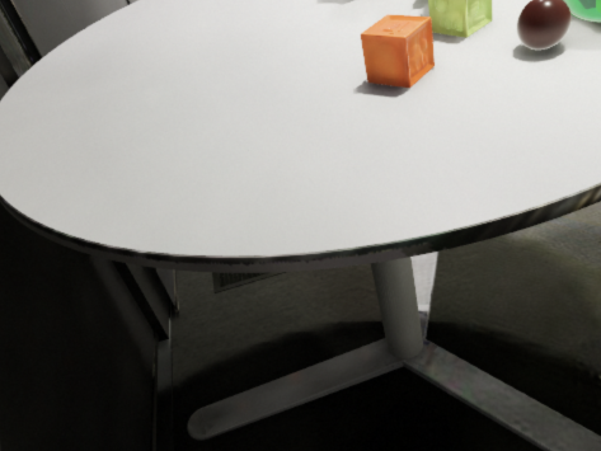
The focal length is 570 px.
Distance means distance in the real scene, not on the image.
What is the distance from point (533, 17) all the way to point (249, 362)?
3.206ft

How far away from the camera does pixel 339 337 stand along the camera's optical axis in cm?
131.5

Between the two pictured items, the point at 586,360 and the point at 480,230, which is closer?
the point at 480,230

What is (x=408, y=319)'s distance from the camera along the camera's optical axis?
1129 millimetres

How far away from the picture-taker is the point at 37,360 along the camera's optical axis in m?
0.824

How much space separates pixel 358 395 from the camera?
1176 millimetres

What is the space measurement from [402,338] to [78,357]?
60.9cm

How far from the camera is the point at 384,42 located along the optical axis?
0.585 meters

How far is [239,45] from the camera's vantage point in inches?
31.86

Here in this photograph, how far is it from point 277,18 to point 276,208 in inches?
19.11

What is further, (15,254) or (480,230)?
(15,254)

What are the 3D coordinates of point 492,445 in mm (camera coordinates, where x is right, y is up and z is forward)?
(357, -409, 1022)

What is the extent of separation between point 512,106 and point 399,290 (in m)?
0.601

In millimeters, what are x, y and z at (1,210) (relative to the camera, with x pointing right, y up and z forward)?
(-430, 21, 864)

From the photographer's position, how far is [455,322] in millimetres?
1272

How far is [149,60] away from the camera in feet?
2.749
